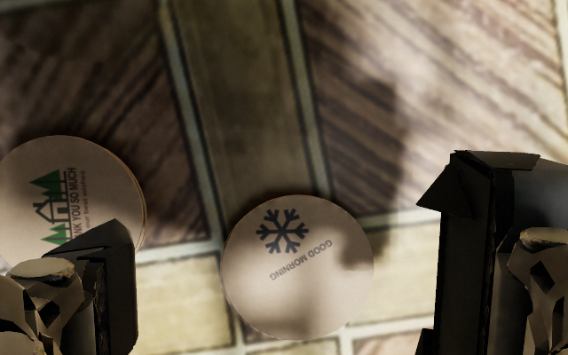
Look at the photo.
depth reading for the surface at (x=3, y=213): 18.8 centimeters
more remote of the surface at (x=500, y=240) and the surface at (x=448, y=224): The surface at (x=448, y=224)
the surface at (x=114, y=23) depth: 18.4 centimeters
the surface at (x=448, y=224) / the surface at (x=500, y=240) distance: 2.1 centimeters
